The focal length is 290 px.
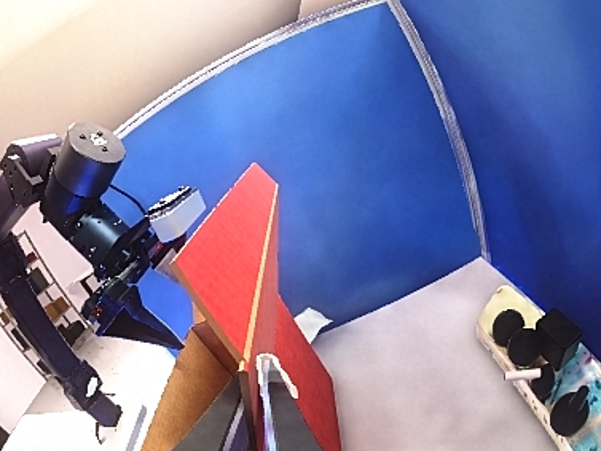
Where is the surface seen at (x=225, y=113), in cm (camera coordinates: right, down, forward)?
(-9.4, -14.2, 33.5)

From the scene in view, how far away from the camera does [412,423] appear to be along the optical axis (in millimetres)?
245

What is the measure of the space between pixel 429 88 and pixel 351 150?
14.7cm

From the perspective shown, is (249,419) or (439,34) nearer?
(249,419)

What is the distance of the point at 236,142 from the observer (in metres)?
0.348

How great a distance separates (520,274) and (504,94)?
0.860 ft

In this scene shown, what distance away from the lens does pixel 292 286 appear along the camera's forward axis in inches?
16.55

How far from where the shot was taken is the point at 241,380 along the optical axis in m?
0.063

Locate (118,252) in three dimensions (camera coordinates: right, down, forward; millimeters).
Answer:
(-162, 24, 219)

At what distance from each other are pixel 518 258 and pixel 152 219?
450mm

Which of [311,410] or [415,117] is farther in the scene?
[415,117]

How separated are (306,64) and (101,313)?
35.0 cm

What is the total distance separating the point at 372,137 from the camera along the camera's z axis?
356 mm

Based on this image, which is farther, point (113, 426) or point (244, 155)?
point (113, 426)

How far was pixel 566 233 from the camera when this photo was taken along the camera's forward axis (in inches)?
8.11

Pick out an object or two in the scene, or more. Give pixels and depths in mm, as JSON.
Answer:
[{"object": "black power adapter", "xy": [550, 345], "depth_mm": 176}]

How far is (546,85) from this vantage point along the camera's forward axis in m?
0.157

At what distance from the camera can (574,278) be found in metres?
0.207
